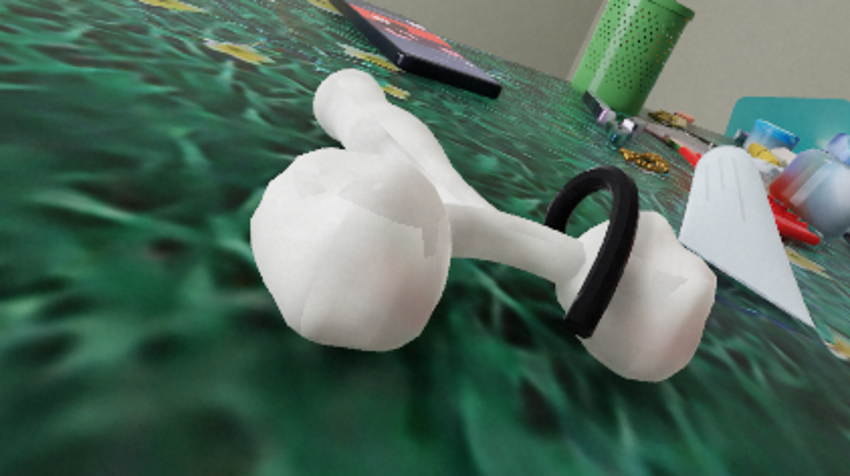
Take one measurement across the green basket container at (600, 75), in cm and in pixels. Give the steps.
True size ≈ 7.1 cm
Edge pixels: (595, 30), (664, 64)
Size in pixels = √((664 − 595)² + (64 − 30)²) = 77 px
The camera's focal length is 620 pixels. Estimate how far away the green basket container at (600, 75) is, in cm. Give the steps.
Distance from the camera = focal length × true size ÷ size in pixels = 620 × 7.1 ÷ 77 = 57.2 cm
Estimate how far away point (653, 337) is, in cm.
11.5
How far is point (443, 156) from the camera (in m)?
0.14
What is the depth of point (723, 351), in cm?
16.4
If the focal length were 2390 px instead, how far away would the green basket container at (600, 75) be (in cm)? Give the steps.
Distance from the camera = focal length × true size ÷ size in pixels = 2390 × 7.1 ÷ 77 = 220.4 cm
